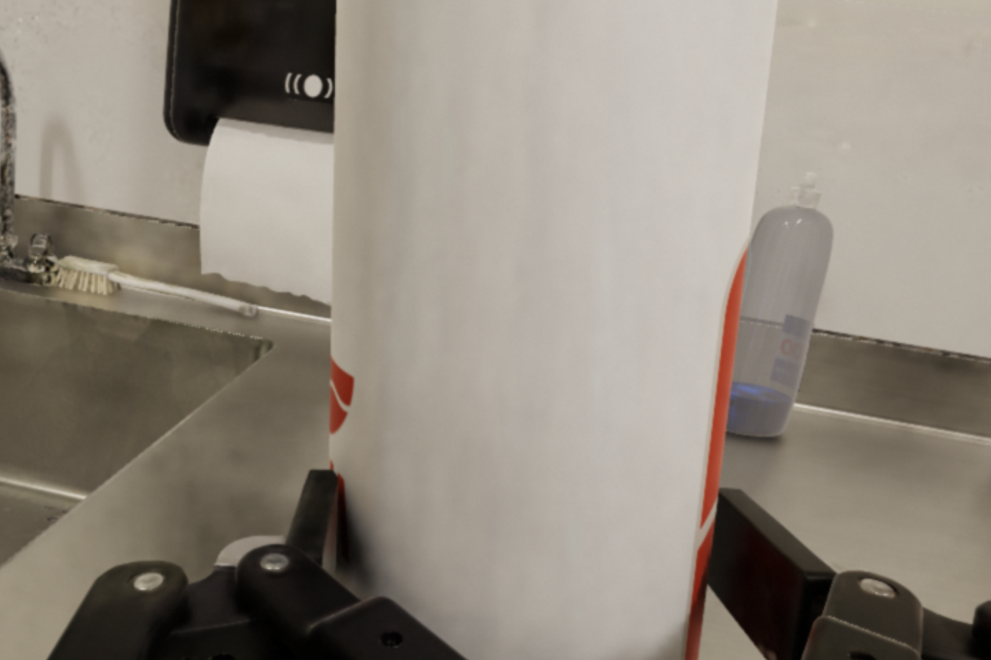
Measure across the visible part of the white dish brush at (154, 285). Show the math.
Physical size ≈ 23.0 cm
Edges: (59, 270), (239, 300)
Size in pixels = √((239 - 59)² + (300 - 270)²) = 182 px
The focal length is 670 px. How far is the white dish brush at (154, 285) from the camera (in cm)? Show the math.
Distance = focal length · physical size / size in pixels = 670 · 23.0 / 182 = 84.7 cm
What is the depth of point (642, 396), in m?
0.117
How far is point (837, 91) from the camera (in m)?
0.752
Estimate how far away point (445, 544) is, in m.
0.124
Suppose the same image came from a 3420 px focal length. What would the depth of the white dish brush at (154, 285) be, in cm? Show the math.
Distance = focal length · physical size / size in pixels = 3420 · 23.0 / 182 = 432.2 cm
